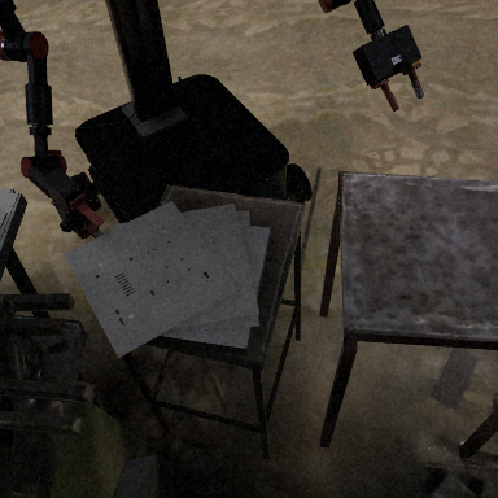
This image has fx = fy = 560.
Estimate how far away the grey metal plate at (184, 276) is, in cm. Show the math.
Actual size ≈ 25.8 cm
Edges: (90, 306), (203, 243)
Size in pixels = sqrt((203 - 90)^2 + (306 - 243)^2) = 129 px
Distance = focal length * actual size / size in pixels = 560 * 25.8 / 129 = 112.0 cm
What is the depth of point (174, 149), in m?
1.817
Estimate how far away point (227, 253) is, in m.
1.135
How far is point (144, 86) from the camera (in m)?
1.804
